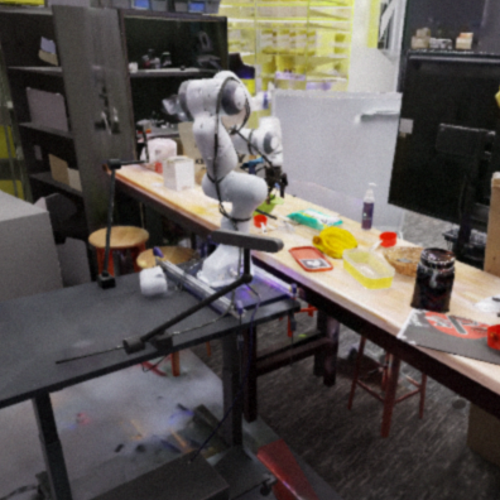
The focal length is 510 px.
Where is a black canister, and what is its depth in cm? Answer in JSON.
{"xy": [431, 299], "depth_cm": 160.0}
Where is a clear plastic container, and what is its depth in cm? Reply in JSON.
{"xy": [379, 278], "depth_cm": 170.7}
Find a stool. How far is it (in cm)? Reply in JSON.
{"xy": [389, 389], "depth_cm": 241.9}
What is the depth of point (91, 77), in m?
3.14
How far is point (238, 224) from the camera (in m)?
1.85
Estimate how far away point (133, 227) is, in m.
3.10
